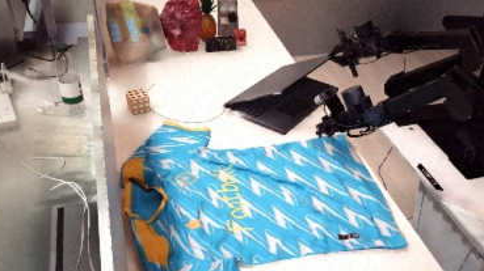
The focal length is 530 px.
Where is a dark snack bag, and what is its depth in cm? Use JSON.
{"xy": [217, 47], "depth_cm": 205.8}
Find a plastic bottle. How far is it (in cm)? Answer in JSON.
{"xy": [68, 85], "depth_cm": 157.5}
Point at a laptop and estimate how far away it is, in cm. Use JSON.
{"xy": [262, 104], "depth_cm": 175.1}
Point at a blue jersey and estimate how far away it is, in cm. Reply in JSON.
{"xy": [184, 224], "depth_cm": 127.9}
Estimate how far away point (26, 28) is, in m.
1.982
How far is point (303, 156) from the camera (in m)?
1.555
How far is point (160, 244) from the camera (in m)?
1.189
